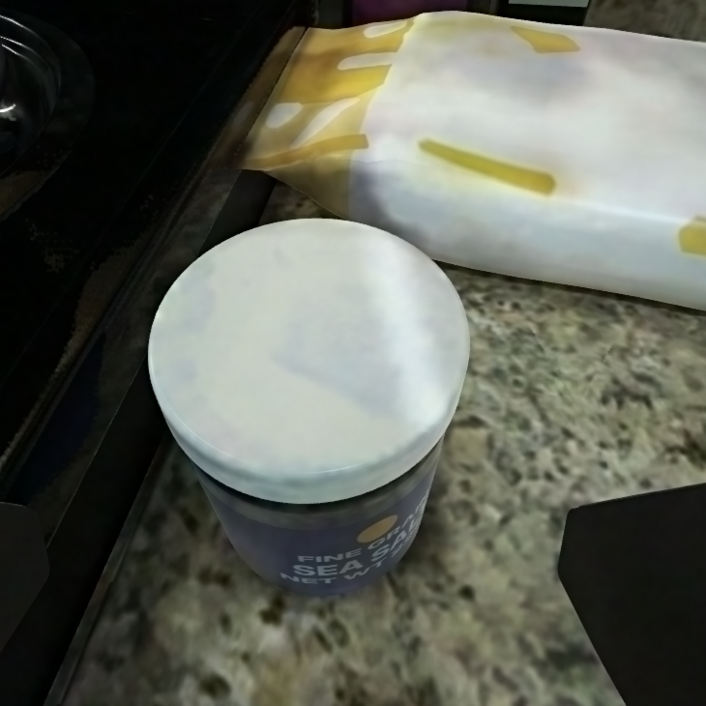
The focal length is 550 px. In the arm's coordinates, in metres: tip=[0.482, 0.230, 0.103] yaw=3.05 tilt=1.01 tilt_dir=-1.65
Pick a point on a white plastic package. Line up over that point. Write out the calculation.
White plastic package: pixel (651, 196)
Spot straight below the gripper: (321, 641)
Error right in the picture ≈ 0.109 m
Error up in the picture ≈ 0.124 m
Picture right, in the arm's axes = (cos(yaw), sin(yaw)) = (cos(3.05), sin(3.05)) = (-0.996, 0.091)
Picture up, in the arm's axes = (-sin(yaw), cos(yaw)) = (-0.091, -0.996)
Move = error right * picture right + error up * picture up = 0.109 * (-0.996, 0.091) + 0.124 * (-0.091, -0.996) = (-0.120, -0.114) m
Goal = tip + move = (0.482, 0.230) + (-0.120, -0.114) = (0.362, 0.116) m
Distance to move = sqrt((-0.120)^2 + (-0.114)^2) = 0.166 m
Lined up before the move (within 0.02 m)? 0.166 >= 0.02, so no
